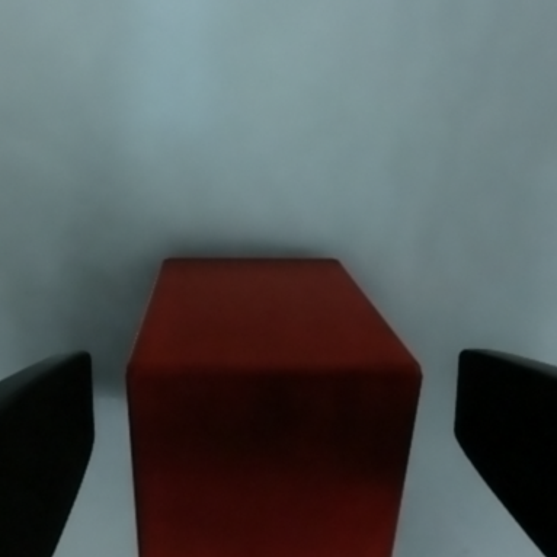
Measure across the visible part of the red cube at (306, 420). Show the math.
True span ≈ 4.8 cm
Edge pixels: (128, 420), (415, 420)
Span in the image = 415 - 128 = 287 px
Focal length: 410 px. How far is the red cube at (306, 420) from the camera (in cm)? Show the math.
Distance from the camera = focal length * true span / span in the image = 410 * 4.8 / 287 = 6.9 cm
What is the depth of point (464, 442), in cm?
8.5
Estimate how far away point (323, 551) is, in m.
0.077
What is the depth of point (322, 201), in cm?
10.9
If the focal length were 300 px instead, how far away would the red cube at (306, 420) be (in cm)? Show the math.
Distance from the camera = focal length * true span / span in the image = 300 * 4.8 / 287 = 5.0 cm
